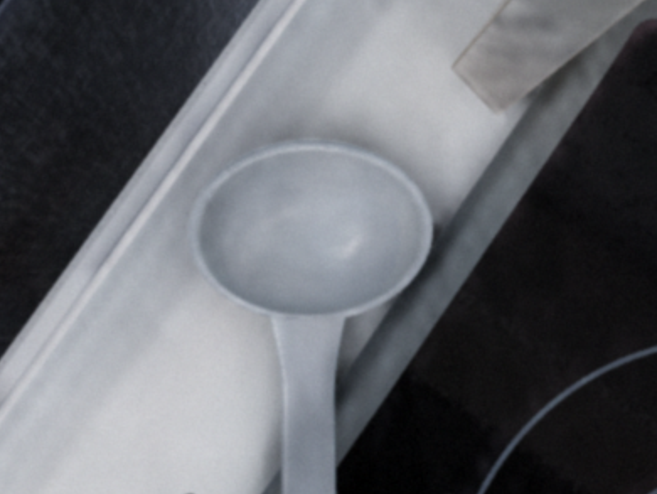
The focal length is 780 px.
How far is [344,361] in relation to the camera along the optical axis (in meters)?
0.145

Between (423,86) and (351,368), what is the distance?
5.5 centimetres

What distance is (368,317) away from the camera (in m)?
0.146

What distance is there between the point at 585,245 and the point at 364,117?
47 millimetres

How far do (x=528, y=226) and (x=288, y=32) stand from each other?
58 millimetres

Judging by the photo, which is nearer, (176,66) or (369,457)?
(369,457)

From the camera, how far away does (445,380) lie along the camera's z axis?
0.143 m

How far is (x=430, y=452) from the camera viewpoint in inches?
5.58

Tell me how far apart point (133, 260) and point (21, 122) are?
0.158 m

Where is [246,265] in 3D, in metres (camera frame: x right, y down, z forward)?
(-0.015, 0.003, 0.141)

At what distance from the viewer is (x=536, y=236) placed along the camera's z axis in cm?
14.6

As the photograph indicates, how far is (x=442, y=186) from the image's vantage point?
0.490 ft

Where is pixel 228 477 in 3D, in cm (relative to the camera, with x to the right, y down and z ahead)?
(-1.9, 4.3, 14.2)

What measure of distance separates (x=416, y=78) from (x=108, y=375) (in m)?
0.081

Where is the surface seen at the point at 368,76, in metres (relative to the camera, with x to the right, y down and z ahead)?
(0.007, -0.033, 0.149)

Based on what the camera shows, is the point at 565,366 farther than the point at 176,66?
No

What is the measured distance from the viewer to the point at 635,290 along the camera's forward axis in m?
0.147

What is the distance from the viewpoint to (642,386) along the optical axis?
0.479 feet

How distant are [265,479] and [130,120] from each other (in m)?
0.294

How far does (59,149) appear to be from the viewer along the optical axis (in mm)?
328
